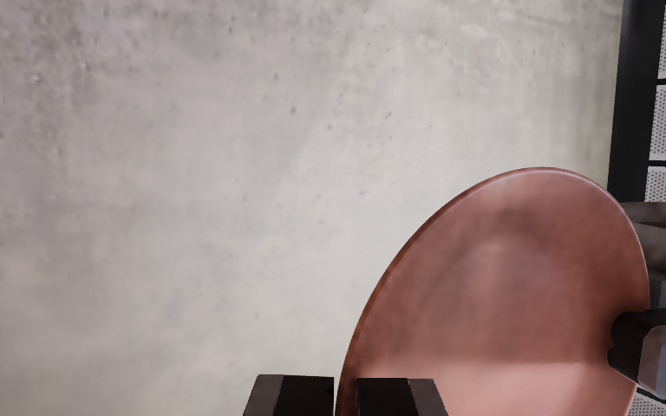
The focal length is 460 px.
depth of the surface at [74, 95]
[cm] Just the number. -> 55.7
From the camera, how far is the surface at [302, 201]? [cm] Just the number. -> 74.6
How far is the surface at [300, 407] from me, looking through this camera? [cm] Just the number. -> 7.5
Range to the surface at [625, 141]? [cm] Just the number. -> 119.5
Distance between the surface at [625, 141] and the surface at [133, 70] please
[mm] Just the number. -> 1191
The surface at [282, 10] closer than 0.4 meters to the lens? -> No
